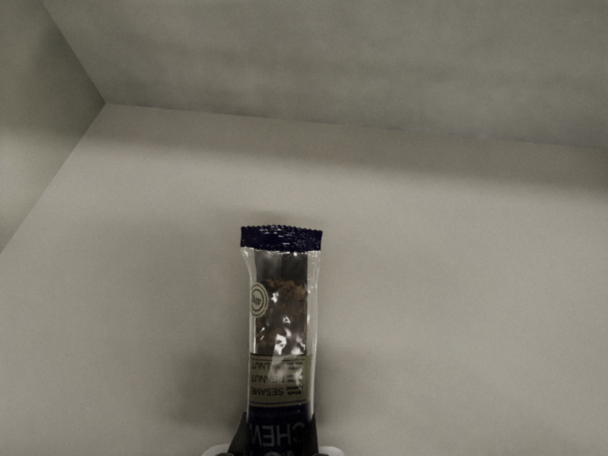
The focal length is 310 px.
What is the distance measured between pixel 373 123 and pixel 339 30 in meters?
0.09

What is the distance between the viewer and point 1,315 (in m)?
0.21

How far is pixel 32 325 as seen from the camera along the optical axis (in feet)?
0.69

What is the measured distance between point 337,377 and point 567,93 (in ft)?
0.96

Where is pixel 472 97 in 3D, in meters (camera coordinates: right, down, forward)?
(0.147, -0.114, 0.271)

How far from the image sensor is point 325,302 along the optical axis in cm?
22.0

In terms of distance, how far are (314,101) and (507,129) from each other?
0.18 meters

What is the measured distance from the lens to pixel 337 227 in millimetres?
252

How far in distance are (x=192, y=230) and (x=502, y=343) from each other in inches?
9.40

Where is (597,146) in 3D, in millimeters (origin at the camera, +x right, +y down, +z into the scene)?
(282, -79, 297)

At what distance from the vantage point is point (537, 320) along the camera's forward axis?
0.704 ft

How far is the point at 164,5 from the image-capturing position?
239mm

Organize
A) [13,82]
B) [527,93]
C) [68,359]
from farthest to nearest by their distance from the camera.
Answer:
[527,93] → [13,82] → [68,359]

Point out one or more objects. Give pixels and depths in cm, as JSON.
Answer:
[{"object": "granola bar", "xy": [276, 396], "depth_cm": 15.2}]

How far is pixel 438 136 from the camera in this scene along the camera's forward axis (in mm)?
307

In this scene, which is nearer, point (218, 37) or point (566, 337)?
point (566, 337)

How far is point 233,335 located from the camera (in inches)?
8.20

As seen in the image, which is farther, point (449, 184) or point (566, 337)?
point (449, 184)
